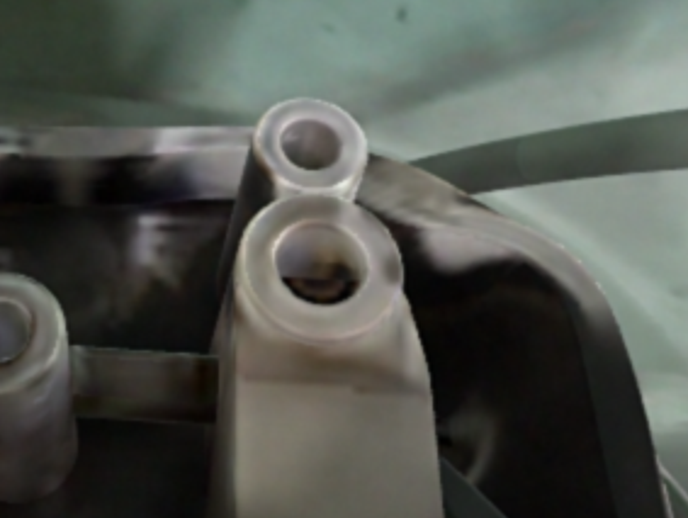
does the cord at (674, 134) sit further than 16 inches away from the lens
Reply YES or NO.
NO
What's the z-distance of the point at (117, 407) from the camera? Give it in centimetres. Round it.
Approximately 11 centimetres
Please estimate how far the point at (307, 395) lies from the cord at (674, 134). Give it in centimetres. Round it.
Approximately 9 centimetres
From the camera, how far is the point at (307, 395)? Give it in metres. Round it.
Approximately 0.10 metres
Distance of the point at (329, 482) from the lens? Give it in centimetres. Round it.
Approximately 10 centimetres
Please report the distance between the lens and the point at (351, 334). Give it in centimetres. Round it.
Approximately 10 centimetres
